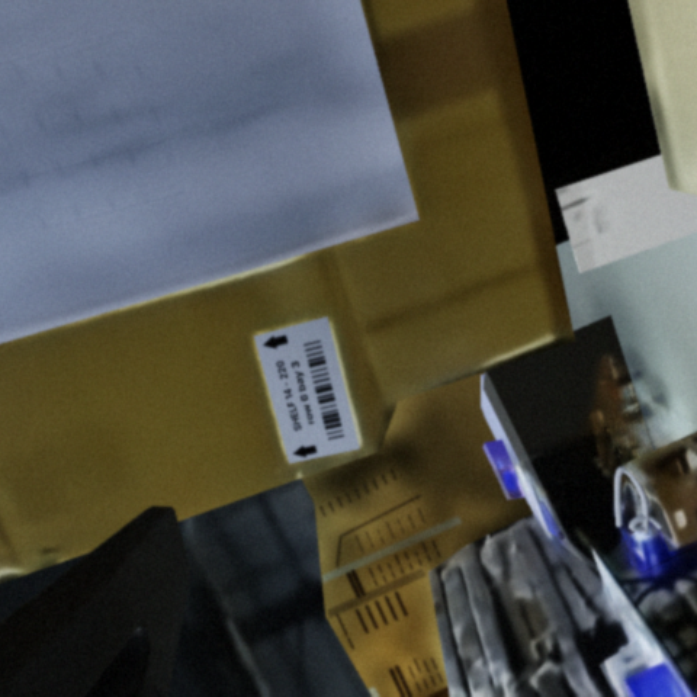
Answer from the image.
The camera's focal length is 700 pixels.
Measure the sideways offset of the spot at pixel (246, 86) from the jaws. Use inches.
5 inches to the left.
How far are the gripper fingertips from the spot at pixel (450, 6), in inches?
16 inches.
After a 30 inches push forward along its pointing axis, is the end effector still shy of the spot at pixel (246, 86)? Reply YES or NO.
NO.
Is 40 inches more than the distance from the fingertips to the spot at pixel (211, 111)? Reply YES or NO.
YES.
